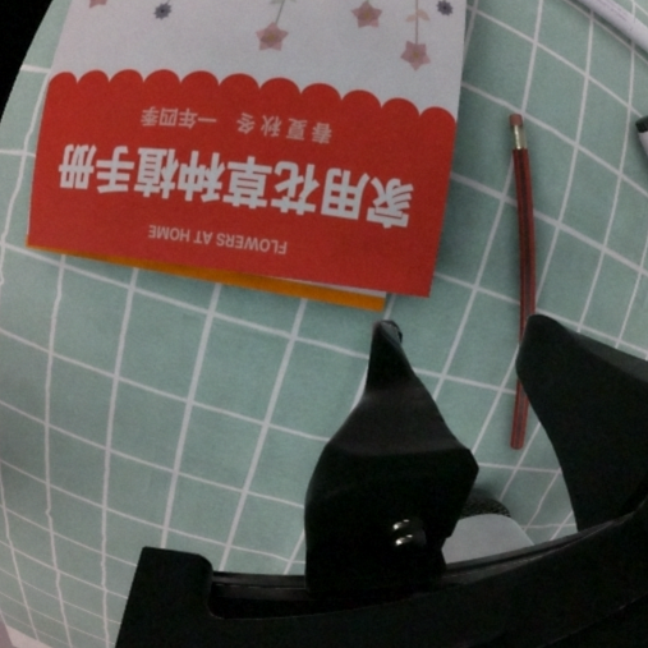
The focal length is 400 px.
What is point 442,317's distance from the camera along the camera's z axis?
18.8 centimetres

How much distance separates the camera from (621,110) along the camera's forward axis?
0.169 meters

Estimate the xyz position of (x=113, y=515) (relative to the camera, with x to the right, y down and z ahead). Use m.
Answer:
(-0.128, 0.122, 0.204)

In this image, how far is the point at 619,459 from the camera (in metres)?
0.070

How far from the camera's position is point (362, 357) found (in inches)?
7.45

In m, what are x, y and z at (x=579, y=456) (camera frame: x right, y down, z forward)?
(0.067, 0.036, 0.086)

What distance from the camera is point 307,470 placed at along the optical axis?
20.2cm

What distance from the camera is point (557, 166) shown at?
6.88 inches

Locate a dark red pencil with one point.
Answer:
(524,290)

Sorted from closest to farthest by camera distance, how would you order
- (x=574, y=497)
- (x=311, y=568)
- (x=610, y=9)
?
(x=311, y=568)
(x=574, y=497)
(x=610, y=9)

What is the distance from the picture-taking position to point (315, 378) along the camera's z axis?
191 millimetres

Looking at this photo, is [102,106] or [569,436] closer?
[569,436]

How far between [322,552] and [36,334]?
0.193 metres

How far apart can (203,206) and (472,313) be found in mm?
135

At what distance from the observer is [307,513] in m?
0.049

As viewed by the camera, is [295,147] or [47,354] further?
[47,354]

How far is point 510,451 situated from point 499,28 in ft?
0.786

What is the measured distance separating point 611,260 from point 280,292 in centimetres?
19.2
